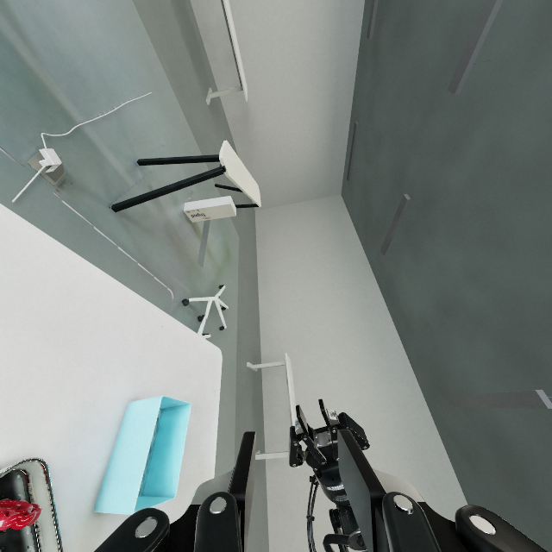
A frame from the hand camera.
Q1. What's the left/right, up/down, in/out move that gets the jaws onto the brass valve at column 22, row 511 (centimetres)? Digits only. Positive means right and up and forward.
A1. -24.4, -11.4, 9.9

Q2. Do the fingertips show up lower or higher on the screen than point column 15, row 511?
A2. higher

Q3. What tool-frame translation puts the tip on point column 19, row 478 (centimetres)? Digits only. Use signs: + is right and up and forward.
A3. -28.4, -10.9, 12.8

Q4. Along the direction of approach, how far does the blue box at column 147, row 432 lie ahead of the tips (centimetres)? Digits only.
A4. 24.1

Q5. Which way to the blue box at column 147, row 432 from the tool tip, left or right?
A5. left

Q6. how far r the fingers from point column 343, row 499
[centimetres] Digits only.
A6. 36.1

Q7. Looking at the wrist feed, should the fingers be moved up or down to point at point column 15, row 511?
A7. down

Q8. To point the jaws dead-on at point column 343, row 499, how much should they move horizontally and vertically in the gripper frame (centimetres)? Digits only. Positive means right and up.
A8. 9.8, -23.4

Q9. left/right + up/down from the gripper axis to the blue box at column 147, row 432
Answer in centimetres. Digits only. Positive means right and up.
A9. -21.6, -12.8

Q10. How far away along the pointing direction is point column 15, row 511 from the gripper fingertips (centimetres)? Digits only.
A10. 9.5

